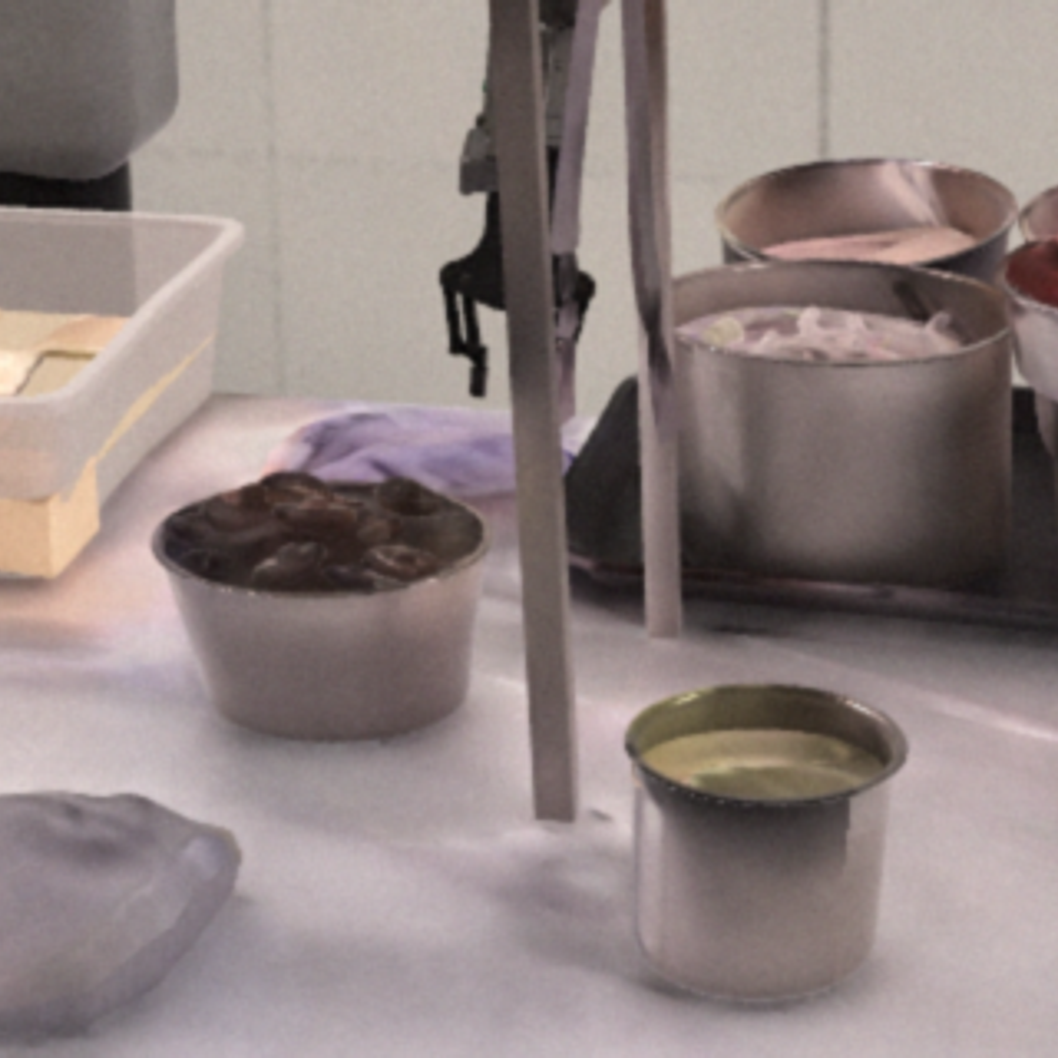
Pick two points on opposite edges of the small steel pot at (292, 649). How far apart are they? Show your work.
True size ≈ 15.2 cm
Edges: (182, 620), (479, 624)
Size in the image = √((479 − 182)² + (624 − 620)²) = 297 px
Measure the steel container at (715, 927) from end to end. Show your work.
True size ≈ 11.4 cm
Edges: (631, 843), (886, 843)
Size in the image = 886 − 631 = 255 px
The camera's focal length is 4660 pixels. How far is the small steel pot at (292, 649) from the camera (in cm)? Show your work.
Depth = focal length × true size ÷ size in the image = 4660 × 15.2 ÷ 297 = 238.5 cm
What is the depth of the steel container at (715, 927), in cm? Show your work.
Depth = focal length × true size ÷ size in the image = 4660 × 11.4 ÷ 255 = 208.3 cm
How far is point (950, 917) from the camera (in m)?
2.165
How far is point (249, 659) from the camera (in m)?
2.363
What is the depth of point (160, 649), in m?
2.503
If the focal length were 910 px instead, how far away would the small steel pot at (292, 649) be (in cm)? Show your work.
Depth = focal length × true size ÷ size in the image = 910 × 15.2 ÷ 297 = 46.6 cm
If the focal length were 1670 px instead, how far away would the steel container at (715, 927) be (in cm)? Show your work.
Depth = focal length × true size ÷ size in the image = 1670 × 11.4 ÷ 255 = 74.7 cm
